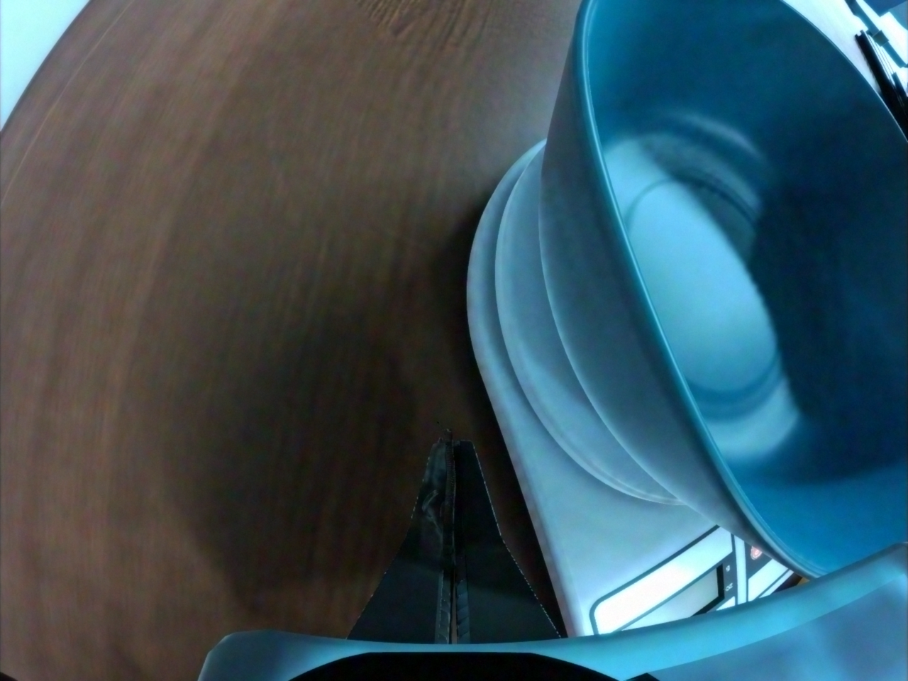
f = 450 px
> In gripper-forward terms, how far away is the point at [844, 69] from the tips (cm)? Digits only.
7.2
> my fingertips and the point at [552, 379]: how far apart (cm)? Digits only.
3.4
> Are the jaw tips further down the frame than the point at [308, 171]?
yes
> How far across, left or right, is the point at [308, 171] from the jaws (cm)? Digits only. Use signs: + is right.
-5.5
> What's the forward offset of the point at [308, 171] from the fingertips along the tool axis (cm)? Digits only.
9.3
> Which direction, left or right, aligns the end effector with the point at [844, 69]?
right
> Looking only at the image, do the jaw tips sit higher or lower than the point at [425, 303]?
lower
